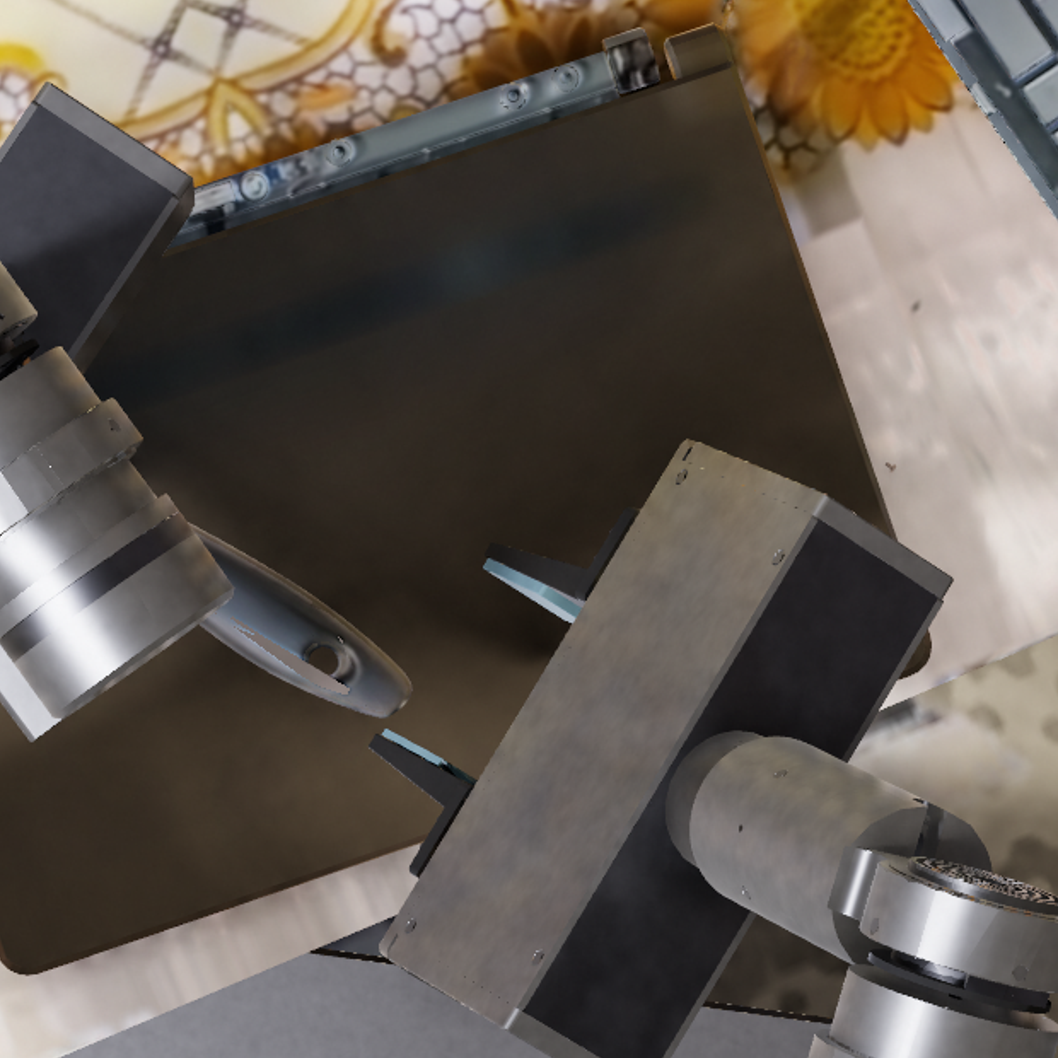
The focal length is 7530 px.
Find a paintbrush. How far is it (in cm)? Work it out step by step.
Position in the image: (275, 622)
Edge pixels: (261, 668), (309, 594)
Size in pixels = sqrt((309 - 261)**2 + (668 - 594)**2) = 88 px
Actual size ~ 2.4 cm
Depth = focal length * actual size / size in pixels = 7530 * 2.4 / 88 = 205.4 cm
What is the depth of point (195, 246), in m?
2.07
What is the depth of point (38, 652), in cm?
170.3
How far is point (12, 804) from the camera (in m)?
2.06
